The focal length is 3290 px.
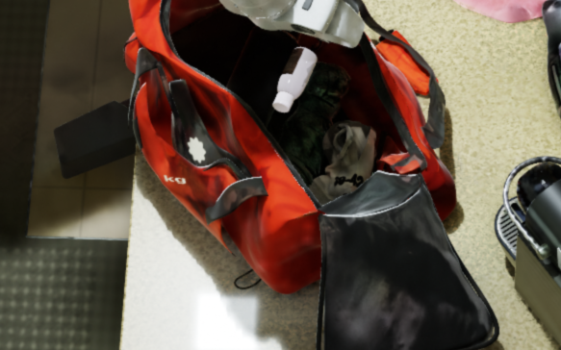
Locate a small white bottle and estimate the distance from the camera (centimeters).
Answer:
[300, 72], 449.0 centimeters

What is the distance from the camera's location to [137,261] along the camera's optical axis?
444.4 centimetres

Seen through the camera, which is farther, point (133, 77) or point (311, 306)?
point (133, 77)

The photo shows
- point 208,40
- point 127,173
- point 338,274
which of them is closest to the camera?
point 338,274

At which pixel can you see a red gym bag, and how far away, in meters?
(381, 297), 4.256 meters

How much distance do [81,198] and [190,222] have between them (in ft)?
3.381

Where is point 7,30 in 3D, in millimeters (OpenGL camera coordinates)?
(-470, 249, -5646)

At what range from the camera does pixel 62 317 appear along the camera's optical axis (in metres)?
5.371

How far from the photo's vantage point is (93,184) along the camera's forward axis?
5492mm

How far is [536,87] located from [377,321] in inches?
19.27

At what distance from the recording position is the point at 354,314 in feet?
13.930

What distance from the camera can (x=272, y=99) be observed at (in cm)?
449.3

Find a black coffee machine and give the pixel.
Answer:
[538,224]

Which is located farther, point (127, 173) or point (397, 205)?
point (127, 173)

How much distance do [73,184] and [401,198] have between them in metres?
1.251

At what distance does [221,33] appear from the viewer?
4.608m

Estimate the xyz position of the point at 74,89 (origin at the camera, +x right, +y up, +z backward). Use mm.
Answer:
(-350, 145, -5583)

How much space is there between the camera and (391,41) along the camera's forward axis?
458.5cm

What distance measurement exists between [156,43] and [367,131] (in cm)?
31.3

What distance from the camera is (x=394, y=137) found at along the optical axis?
4520 millimetres
